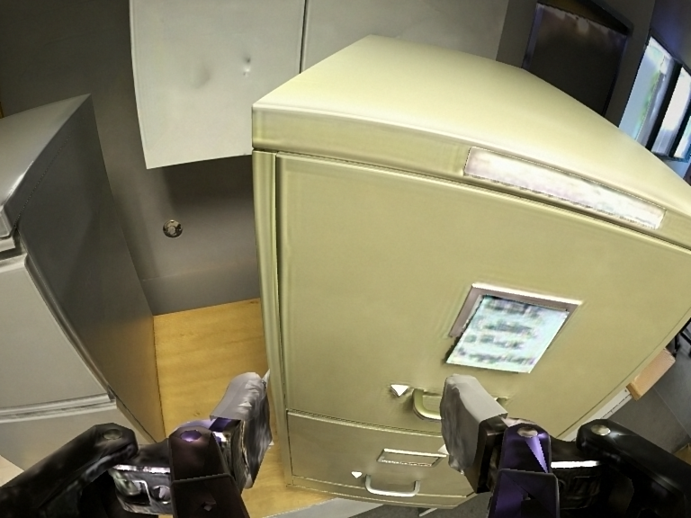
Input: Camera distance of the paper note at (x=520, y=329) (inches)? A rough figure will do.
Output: 9 inches
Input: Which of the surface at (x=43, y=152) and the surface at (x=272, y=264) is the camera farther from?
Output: the surface at (x=43, y=152)
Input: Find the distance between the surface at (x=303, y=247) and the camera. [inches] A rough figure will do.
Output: 9 inches
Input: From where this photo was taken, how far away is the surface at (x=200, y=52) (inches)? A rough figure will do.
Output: 25 inches
